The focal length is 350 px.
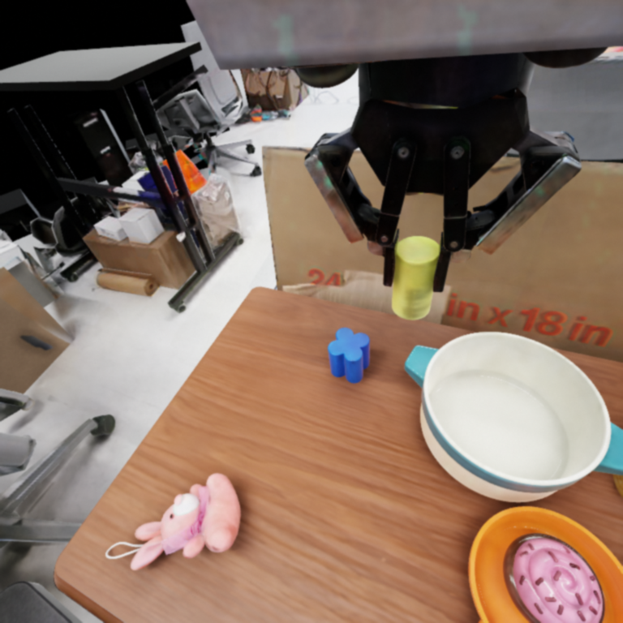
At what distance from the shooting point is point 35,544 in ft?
3.195

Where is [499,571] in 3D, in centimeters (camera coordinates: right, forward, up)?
(12.8, 23.5, -17.7)

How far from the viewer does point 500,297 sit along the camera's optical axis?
1.231 feet

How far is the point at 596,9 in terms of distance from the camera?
0.219 ft

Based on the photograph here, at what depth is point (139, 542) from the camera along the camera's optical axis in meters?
0.277

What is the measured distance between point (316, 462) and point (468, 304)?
0.243m

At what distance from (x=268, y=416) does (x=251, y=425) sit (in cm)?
1.9

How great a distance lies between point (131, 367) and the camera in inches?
53.87

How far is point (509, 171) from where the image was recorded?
1.002 ft

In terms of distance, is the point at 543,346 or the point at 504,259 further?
the point at 504,259

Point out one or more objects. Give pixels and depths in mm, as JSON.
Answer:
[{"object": "pink plush toy", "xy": [195, 519], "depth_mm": 259}, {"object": "chair", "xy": [32, 530], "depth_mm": 844}, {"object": "white box", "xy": [141, 220], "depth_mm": 1450}]

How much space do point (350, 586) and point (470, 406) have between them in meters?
0.176

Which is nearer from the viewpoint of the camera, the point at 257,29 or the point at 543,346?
the point at 257,29

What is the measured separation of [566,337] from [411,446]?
8.60 inches

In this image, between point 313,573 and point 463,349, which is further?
point 463,349

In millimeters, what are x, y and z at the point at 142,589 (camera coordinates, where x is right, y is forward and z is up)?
(-125, 256, -206)

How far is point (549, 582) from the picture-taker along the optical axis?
0.626ft

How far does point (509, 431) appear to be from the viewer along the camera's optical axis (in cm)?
29.8
